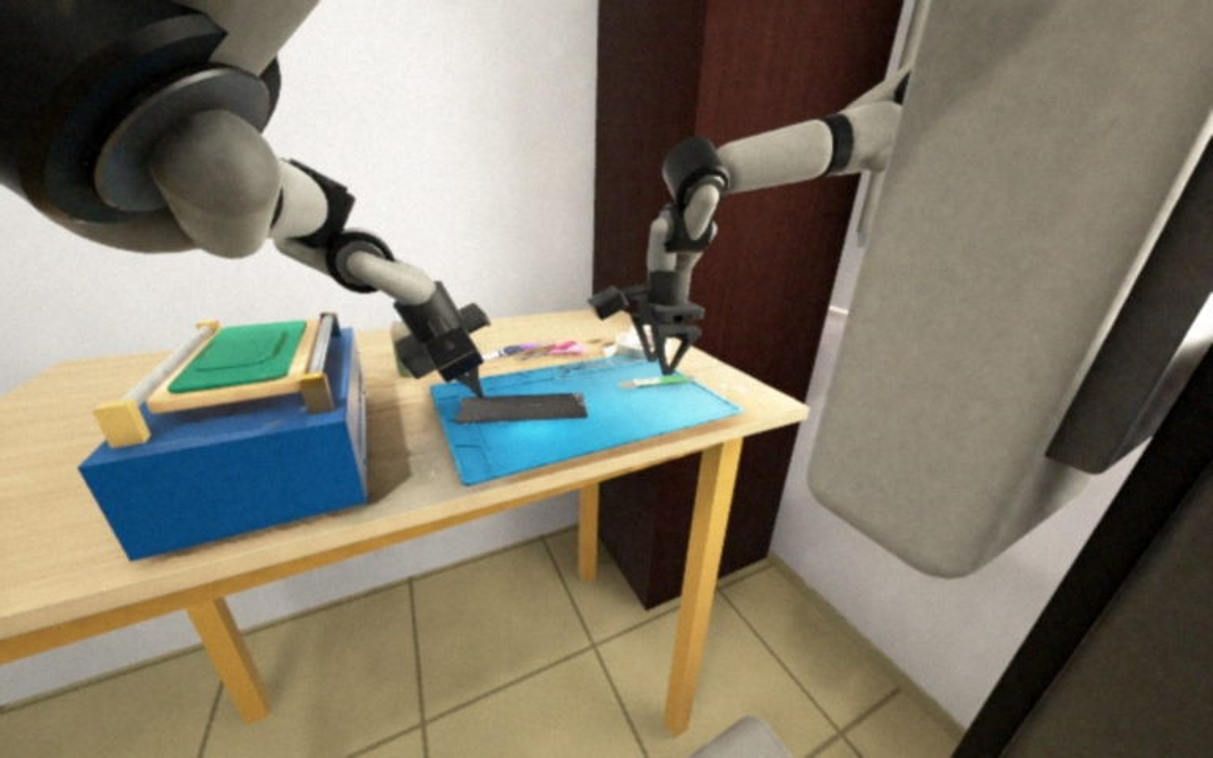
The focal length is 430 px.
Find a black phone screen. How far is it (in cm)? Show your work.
Position in the image: (577, 408)
Edges: (458, 410), (585, 405)
Size in the image = √((585 - 458)² + (410 - 405)²) = 127 px
Real size ≈ 16.1 cm
Depth = focal length × real size / size in the image = 430 × 16.1 / 127 = 54.5 cm
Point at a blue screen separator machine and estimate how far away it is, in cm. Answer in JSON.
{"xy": [171, 469], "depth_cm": 29.7}
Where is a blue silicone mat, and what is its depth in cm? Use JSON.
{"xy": [638, 412], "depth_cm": 55.2}
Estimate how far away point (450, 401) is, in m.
0.564
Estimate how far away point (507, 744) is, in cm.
92.6
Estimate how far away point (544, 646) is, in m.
1.127
